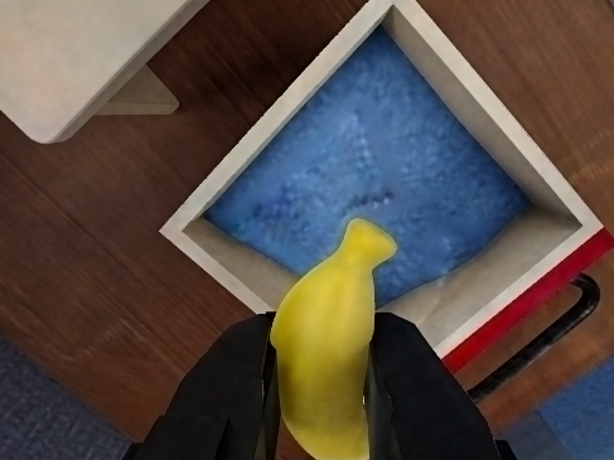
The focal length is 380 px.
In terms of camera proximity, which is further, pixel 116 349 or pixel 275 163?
pixel 116 349

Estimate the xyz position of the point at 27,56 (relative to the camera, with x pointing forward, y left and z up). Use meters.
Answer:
(0.109, 0.077, 0.048)

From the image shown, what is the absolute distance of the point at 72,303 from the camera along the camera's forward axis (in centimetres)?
24.8

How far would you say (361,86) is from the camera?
148 mm

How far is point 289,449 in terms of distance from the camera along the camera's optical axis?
277 mm

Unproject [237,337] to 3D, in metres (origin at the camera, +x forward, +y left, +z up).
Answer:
(0.088, 0.015, -0.024)

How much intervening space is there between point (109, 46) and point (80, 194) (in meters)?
0.145

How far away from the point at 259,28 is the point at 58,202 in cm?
15.1

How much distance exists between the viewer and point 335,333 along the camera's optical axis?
0.261 ft

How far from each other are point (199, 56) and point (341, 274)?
16.9 cm

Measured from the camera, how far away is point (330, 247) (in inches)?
7.30

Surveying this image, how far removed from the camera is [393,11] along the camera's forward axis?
0.118 meters

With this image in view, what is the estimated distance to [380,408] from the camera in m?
0.068

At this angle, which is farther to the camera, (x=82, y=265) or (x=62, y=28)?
(x=82, y=265)

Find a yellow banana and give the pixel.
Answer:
(308, 368)

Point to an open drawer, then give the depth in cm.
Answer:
(473,299), 15.1 cm

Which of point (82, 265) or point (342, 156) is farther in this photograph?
point (82, 265)

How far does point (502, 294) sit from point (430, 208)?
0.052 meters

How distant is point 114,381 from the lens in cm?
26.5
